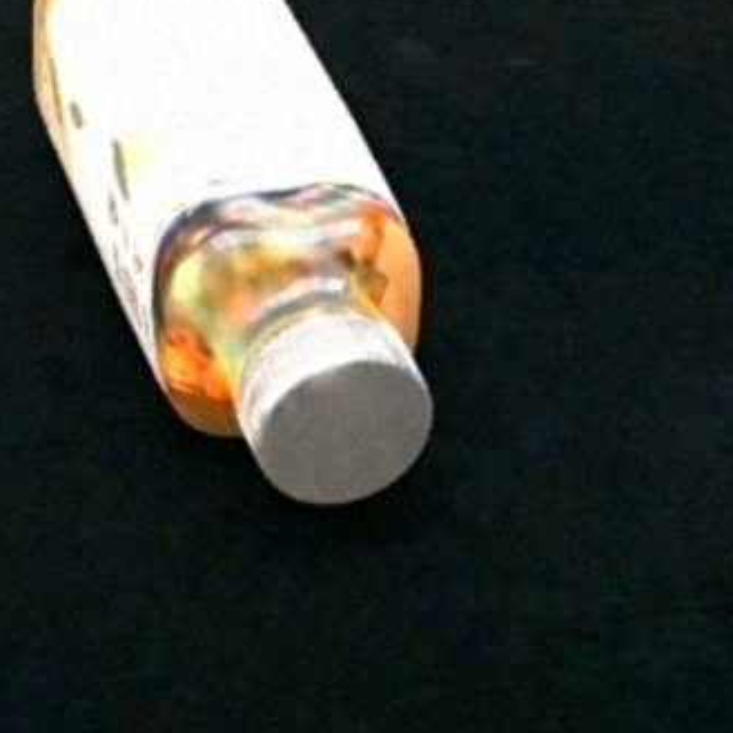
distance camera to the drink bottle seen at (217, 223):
82.8cm
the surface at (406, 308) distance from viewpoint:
84.2cm
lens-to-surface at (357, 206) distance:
83.4cm
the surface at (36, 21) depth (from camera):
93.1cm
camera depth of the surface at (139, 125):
86.2cm
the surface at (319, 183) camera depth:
83.9cm
